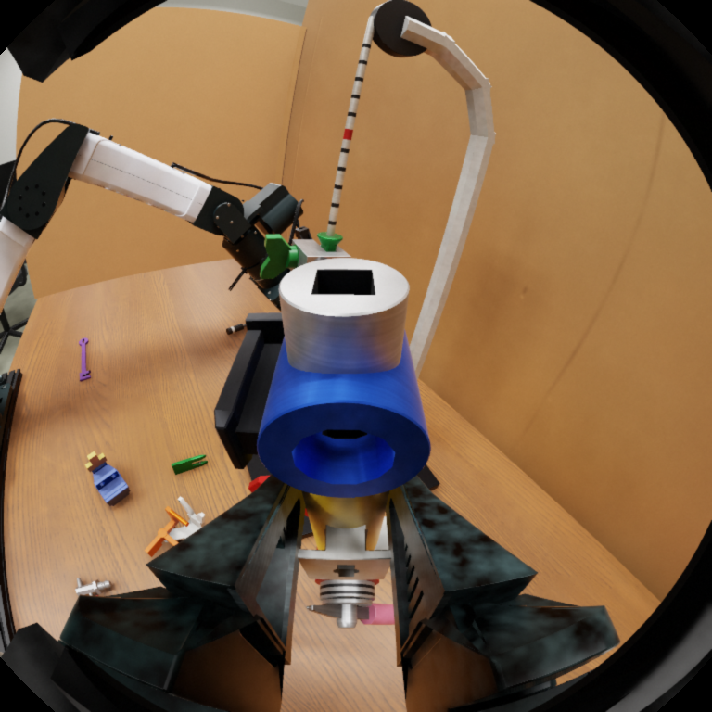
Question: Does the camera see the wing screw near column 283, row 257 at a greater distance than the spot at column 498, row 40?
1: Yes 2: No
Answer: 2

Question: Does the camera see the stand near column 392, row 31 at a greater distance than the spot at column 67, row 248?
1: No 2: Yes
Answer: 1

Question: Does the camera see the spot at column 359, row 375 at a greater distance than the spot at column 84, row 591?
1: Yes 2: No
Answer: 2

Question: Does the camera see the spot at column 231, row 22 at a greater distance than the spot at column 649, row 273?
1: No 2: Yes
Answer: 2

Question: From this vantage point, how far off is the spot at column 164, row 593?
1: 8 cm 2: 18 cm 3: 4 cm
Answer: 3

